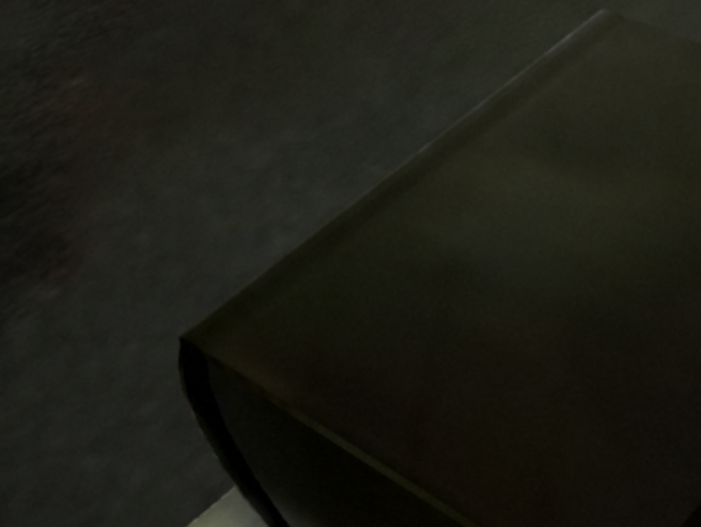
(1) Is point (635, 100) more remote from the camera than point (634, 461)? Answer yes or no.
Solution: yes
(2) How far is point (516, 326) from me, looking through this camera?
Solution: In camera coordinates, point (516, 326) has a depth of 0.212 metres.
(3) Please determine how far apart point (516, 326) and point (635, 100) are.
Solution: As the crow flies, point (516, 326) to point (635, 100) is 0.061 metres.
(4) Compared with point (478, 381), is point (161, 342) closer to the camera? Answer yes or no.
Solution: no
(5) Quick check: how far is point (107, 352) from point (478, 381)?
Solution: The direct distance between point (107, 352) and point (478, 381) works out to 1.350 metres.
